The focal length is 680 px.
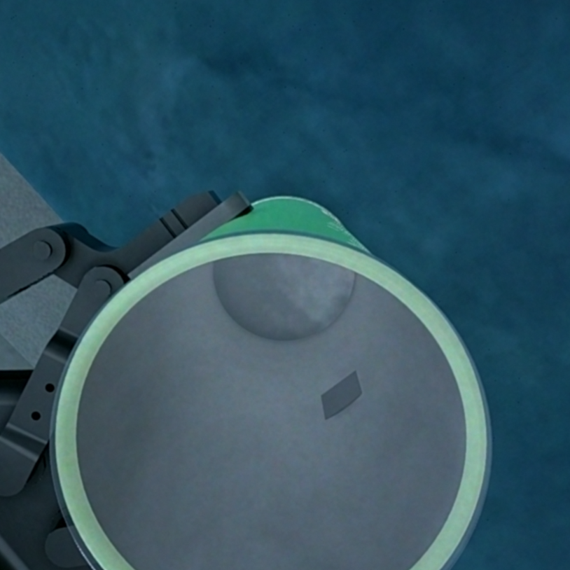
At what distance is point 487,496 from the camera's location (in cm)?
36.0

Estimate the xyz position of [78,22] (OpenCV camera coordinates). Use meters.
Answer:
(-0.104, -0.132, 0.336)

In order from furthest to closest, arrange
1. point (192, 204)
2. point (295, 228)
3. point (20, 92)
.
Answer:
point (20, 92), point (192, 204), point (295, 228)

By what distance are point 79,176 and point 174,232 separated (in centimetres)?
21.2

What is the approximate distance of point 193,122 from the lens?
334 mm

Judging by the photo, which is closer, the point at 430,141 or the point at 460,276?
the point at 430,141

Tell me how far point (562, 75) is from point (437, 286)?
0.351 feet

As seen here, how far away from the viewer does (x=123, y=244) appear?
0.38m

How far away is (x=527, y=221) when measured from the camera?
0.958ft

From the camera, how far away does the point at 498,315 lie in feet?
1.03

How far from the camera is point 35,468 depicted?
0.620 ft

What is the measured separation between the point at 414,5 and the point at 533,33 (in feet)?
0.16

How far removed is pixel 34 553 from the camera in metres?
0.20

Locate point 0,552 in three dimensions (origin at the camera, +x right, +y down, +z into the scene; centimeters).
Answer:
(-8.2, 7.7, 19.7)

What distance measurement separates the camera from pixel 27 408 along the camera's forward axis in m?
0.18

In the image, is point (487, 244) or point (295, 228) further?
point (487, 244)

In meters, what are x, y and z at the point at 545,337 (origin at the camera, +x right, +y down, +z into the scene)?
(0.119, 0.024, 0.311)

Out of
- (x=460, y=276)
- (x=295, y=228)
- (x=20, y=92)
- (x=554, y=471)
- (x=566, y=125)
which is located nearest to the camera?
(x=295, y=228)

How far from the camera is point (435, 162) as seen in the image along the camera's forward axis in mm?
297

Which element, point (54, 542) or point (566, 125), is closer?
point (54, 542)

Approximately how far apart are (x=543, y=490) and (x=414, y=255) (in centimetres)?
13.9

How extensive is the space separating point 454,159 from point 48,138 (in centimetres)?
22.2

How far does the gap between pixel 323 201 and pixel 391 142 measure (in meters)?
0.04
